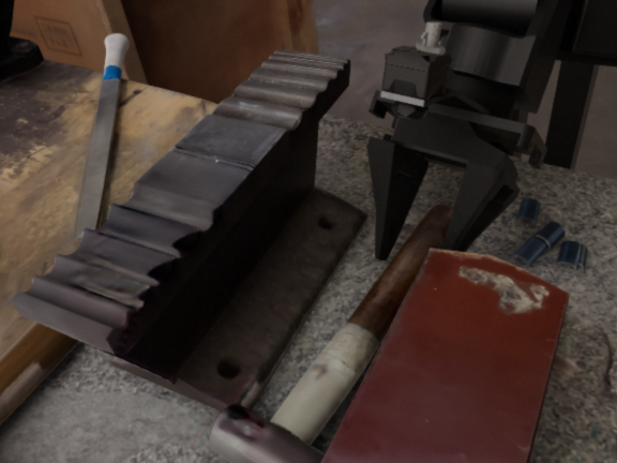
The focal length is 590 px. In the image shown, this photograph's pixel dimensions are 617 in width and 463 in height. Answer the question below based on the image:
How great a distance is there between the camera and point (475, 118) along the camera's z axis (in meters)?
0.340

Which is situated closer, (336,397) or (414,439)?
(414,439)

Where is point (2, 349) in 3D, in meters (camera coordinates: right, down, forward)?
(-0.225, 0.087, 0.441)

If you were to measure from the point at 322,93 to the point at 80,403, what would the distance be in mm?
242

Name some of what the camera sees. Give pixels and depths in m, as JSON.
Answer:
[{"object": "grey grooved anvil", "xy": [250, 214], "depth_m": 0.374}, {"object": "grey flat file", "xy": [95, 192], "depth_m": 0.560}]

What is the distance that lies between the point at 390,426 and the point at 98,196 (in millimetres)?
395

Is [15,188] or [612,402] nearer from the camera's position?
[612,402]

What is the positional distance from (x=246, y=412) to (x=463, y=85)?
22.3 centimetres

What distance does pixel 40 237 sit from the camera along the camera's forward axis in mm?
530

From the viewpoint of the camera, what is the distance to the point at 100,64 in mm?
1503

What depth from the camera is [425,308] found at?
0.991 ft

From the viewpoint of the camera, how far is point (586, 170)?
196.4cm

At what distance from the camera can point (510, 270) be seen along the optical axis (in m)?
0.314

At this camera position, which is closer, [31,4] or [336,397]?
[336,397]

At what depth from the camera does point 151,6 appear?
162.5cm

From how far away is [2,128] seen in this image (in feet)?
2.190

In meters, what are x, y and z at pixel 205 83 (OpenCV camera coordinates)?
(-0.329, -0.473, 1.901)

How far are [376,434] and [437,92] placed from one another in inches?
6.58
